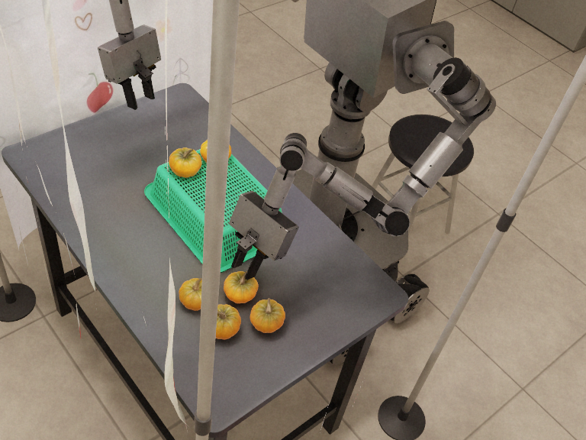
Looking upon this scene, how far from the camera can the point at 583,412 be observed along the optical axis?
2401mm

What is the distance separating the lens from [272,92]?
337.6cm

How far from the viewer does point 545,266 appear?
9.300ft

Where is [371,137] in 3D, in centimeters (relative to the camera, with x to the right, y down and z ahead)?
(37.1, -38.5, 324.1)

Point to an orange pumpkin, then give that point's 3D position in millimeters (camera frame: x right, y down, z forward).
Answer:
[249,289], at (-102, 160, 1599)

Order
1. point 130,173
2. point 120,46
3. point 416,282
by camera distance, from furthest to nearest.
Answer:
1. point 416,282
2. point 130,173
3. point 120,46

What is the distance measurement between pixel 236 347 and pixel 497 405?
1.225 meters

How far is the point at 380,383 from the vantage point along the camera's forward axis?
2.378 metres

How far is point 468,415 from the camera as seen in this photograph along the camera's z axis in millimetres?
2338

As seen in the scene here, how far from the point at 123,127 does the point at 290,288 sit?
0.714 metres

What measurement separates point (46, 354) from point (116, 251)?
815mm

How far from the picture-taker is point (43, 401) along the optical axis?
2190mm

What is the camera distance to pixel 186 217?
5.598 feet

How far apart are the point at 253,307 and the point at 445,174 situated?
1162mm

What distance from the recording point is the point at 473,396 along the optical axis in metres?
2.389

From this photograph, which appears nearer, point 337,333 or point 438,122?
point 337,333

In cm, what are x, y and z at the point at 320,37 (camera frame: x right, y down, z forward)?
(7.5, -49.0, 185.2)

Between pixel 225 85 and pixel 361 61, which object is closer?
pixel 225 85
